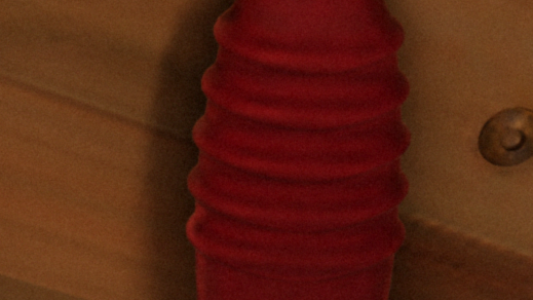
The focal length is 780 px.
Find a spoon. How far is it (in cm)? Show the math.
Location: (311, 183)
Edges: (189, 239), (402, 244)
Apparent size = √((402 − 189)² + (244 − 239)²) = 213 px
Physical size ≈ 2.4 cm
Depth = focal length × physical size / apparent size = 780 × 2.4 / 213 = 8.8 cm
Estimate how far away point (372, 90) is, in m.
0.078
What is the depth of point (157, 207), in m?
0.105
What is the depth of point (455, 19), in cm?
9.1
